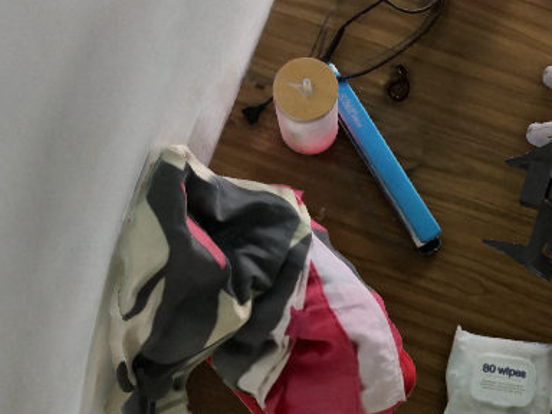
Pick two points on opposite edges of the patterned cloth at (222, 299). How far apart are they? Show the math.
True size: about 30.7 cm
Edges: (115, 285), (393, 323)
Apparent size = sqrt((393 - 115)^2 + (323 - 285)^2) = 281 px
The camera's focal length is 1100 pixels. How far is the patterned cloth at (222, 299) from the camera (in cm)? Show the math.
Depth = focal length * true size / apparent size = 1100 * 30.7 / 281 = 120.2 cm
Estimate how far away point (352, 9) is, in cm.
145.9
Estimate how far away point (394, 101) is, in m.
1.432
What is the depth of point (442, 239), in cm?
139.2
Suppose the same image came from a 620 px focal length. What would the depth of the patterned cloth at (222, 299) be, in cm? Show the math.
Depth = focal length * true size / apparent size = 620 * 30.7 / 281 = 67.7 cm
